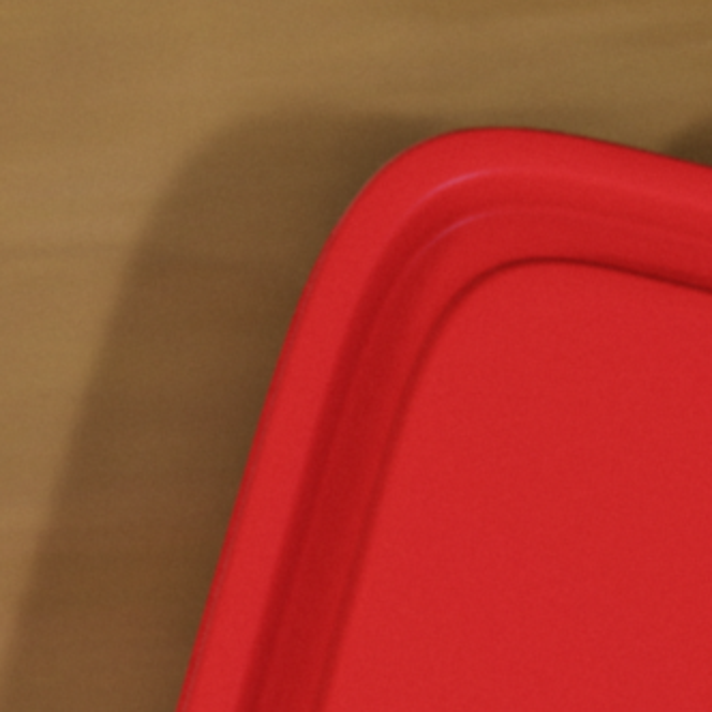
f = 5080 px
How far away does the spot at pixel (58, 258) sit from the point where this was shot? Answer: About 60 cm.
What distance separates the spot at pixel (404, 78) from the camera? Answer: About 61 cm.
For this image, determine the depth of the spot at pixel (432, 693). Answer: About 55 cm.
